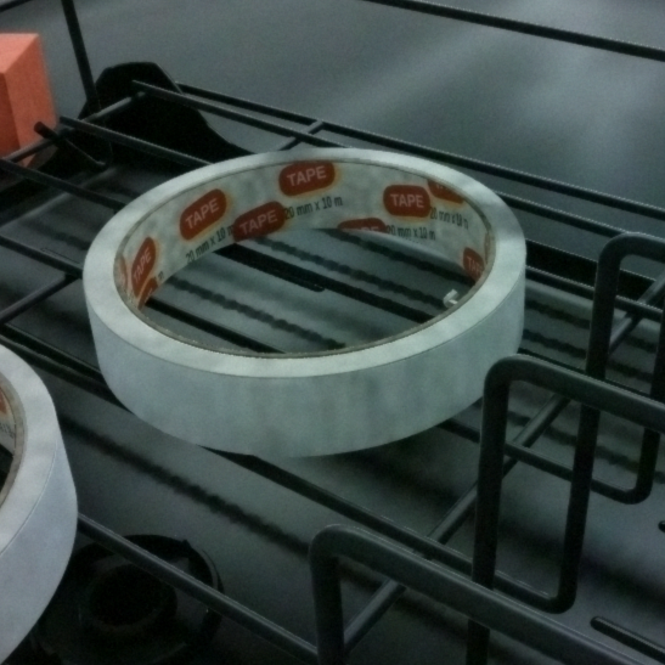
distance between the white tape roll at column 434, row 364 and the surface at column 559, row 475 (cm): 3.0
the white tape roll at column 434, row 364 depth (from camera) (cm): 21.4
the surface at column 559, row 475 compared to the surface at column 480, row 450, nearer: surface at column 480, row 450
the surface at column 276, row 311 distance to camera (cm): 30.4
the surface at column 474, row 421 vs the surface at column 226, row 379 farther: surface at column 474, row 421
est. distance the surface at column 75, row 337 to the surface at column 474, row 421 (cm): 10.6
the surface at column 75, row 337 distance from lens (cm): 30.1
